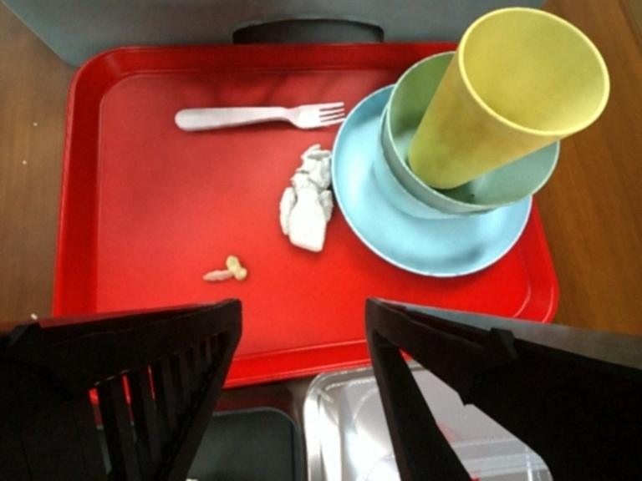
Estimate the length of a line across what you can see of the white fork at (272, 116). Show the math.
True size ≈ 15.8 cm
Edges: (175, 121), (344, 114)
Size in the image = √((344 - 175)² + (121 - 114)²) = 169 px
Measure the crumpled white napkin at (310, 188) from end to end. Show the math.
True size ≈ 8.5 cm
Edges: (295, 245), (321, 151)
Size in the image = √((321 - 295)² + (245 - 151)²) = 98 px
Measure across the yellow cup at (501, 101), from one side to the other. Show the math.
True size ≈ 7.2 cm
Edges: (468, 29), (526, 155)
Size in the image = √((526 - 468)² + (155 - 29)²) = 139 px
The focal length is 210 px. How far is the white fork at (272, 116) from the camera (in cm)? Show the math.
Distance = focal length × true size / size in the image = 210 × 15.8 / 169 = 19.6 cm
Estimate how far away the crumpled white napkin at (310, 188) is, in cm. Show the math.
Distance = focal length × true size / size in the image = 210 × 8.5 / 98 = 18.2 cm
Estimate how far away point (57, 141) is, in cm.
19.7
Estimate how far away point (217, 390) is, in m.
0.062
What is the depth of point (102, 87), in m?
0.200
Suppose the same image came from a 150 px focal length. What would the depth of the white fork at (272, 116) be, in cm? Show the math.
Distance = focal length × true size / size in the image = 150 × 15.8 / 169 = 14.0 cm
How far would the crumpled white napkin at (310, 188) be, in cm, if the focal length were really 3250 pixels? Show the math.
Distance = focal length × true size / size in the image = 3250 × 8.5 / 98 = 281.9 cm
